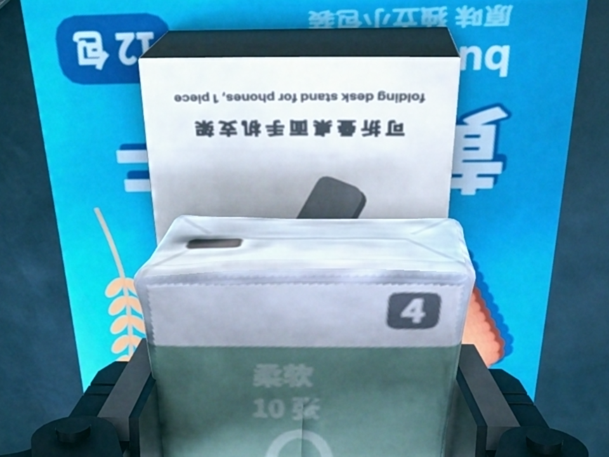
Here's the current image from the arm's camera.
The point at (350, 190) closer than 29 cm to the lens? yes
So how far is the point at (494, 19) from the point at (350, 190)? about 5.2 cm
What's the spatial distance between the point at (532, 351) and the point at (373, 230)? about 10.2 cm
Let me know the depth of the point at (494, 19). about 17.9 cm
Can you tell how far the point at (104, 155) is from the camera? about 20.0 cm
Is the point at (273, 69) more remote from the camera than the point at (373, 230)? yes
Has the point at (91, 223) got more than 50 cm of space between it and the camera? no
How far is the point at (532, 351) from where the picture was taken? about 21.6 cm
